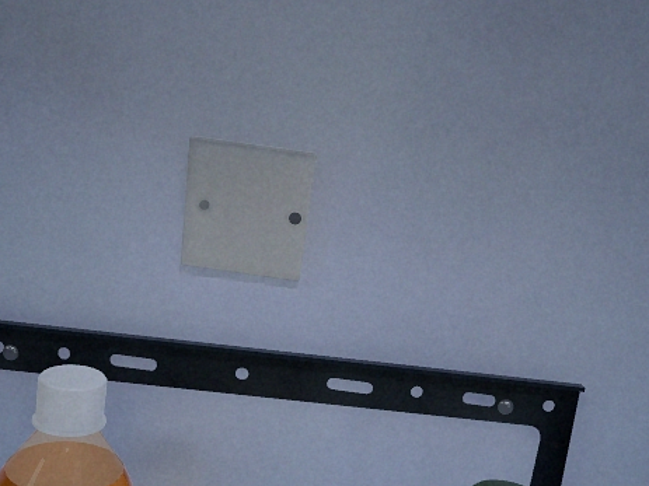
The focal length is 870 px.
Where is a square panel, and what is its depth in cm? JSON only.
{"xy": [226, 226], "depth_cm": 57.3}
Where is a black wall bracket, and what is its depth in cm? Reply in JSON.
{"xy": [98, 348], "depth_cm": 59.7}
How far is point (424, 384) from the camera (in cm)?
60.7
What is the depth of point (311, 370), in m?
0.603
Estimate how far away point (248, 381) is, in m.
0.605
